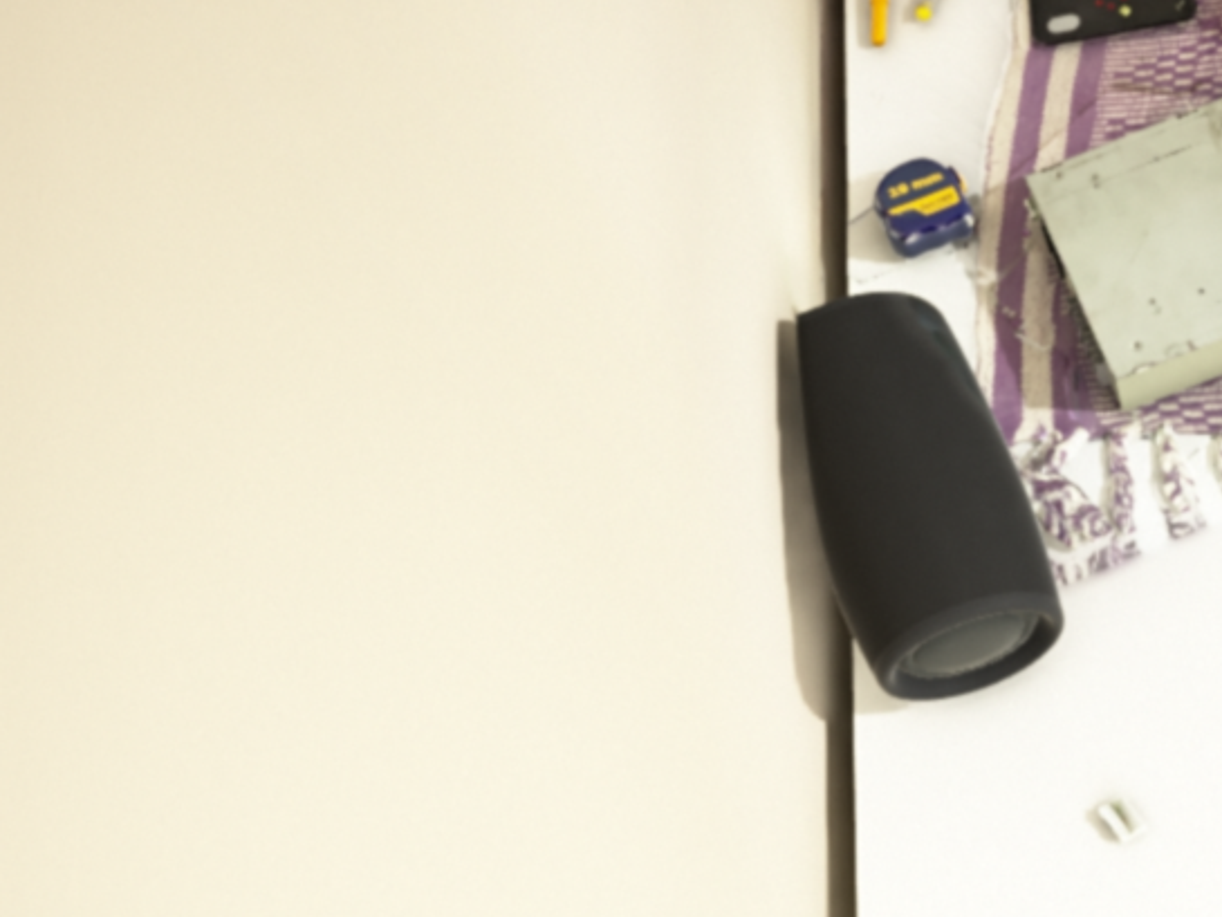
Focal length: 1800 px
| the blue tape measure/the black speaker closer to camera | the black speaker |
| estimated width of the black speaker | 12.6 cm |
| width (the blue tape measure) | 6.6 cm |
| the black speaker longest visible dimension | 25.8 cm |
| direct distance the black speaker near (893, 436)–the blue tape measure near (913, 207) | 25.0 cm |
